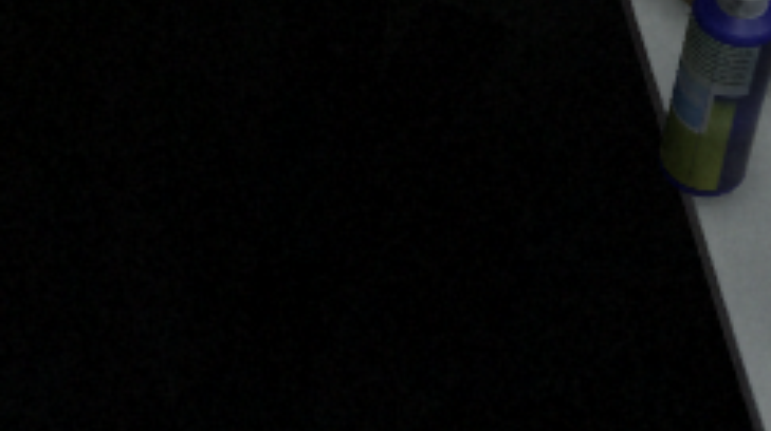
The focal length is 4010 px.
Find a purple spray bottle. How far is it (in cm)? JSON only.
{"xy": [718, 125], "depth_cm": 219.7}
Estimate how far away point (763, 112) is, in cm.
229.7
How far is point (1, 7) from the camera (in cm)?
319.1
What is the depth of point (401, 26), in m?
3.25
